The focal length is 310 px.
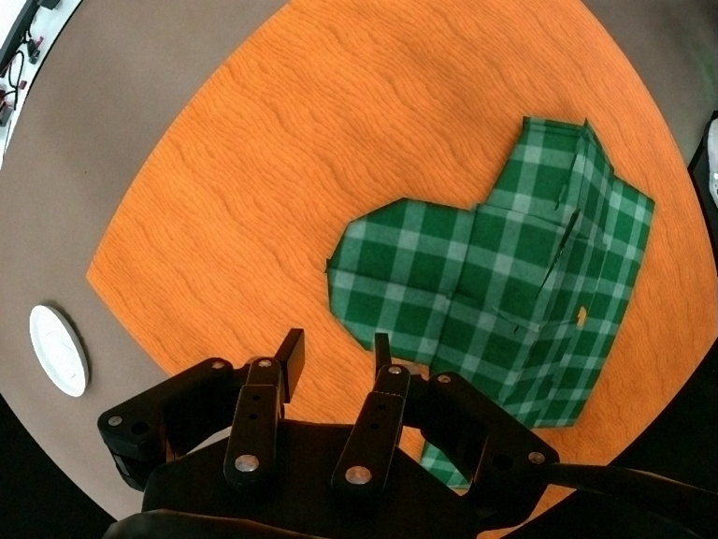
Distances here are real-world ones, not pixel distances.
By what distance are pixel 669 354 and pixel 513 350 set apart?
0.980 ft

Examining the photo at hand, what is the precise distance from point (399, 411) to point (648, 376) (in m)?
0.417

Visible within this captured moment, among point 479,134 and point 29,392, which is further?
point 29,392

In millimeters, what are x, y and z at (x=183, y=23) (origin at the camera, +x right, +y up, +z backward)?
(-226, 317, -271)

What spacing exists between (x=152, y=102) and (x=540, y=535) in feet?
2.842

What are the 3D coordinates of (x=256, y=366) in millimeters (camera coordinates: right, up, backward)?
(-39, -37, -112)

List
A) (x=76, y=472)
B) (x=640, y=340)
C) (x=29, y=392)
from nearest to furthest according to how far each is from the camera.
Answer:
(x=640, y=340) → (x=29, y=392) → (x=76, y=472)

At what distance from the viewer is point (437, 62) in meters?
0.205

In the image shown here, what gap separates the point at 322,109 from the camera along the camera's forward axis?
21.8 cm

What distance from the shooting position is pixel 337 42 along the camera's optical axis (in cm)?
20.4

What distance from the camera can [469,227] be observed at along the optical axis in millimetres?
230

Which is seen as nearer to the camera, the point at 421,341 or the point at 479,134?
the point at 479,134

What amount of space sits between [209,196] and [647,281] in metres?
0.442

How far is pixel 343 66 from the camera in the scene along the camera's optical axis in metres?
0.209

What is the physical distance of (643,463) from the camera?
264 mm

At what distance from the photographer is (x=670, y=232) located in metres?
0.224

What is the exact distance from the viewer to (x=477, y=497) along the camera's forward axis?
6.3 cm
